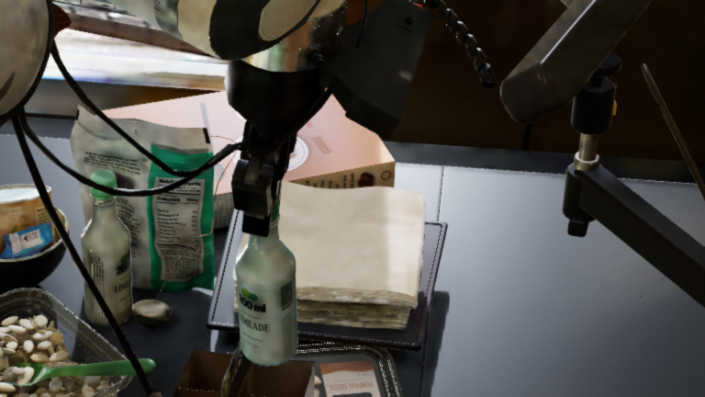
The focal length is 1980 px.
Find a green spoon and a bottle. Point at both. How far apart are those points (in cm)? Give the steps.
Green spoon: at (45, 373), depth ≈ 182.7 cm
Bottle: at (270, 293), depth ≈ 156.9 cm
Gap across the image ≈ 23.5 cm
Depth gap = 182.7 - 156.9 = 25.8 cm
Total distance = √(gap across the image² + depth gap²) = √(23.5² + 25.8²) = 34.9 cm
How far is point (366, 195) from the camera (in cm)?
201.9
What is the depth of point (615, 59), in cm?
118.4
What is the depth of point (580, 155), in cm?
121.9
